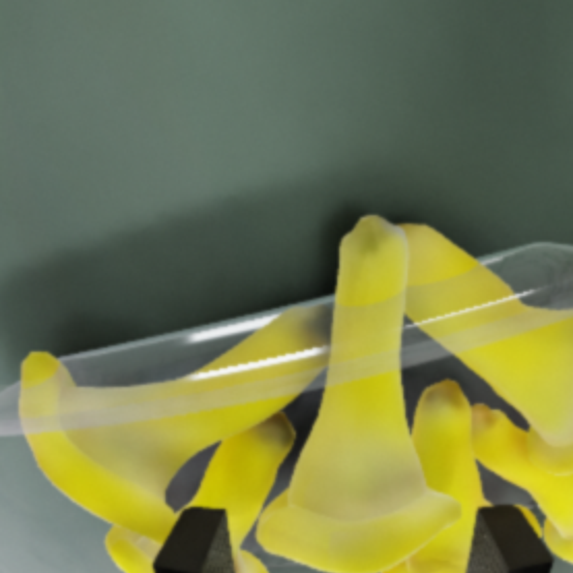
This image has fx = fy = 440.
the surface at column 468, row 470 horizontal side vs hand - right
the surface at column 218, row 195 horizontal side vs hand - left
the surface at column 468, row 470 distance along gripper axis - 2.2 centimeters
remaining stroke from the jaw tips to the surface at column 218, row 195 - 1.2 centimeters
